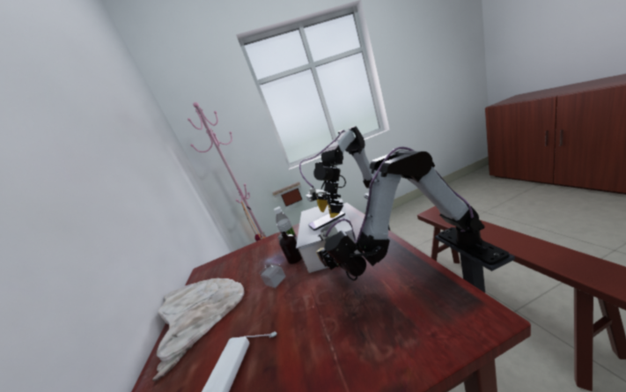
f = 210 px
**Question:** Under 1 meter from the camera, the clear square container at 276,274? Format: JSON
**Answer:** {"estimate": true}

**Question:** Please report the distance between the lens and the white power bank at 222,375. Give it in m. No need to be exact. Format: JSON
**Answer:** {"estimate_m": 0.53}

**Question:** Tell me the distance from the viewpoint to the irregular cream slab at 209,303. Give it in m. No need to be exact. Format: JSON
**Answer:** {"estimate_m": 0.84}

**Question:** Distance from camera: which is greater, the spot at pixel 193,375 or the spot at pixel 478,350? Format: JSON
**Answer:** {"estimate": "spot at pixel 193,375"}

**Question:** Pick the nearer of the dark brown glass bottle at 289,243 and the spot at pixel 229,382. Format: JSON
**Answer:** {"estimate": "spot at pixel 229,382"}

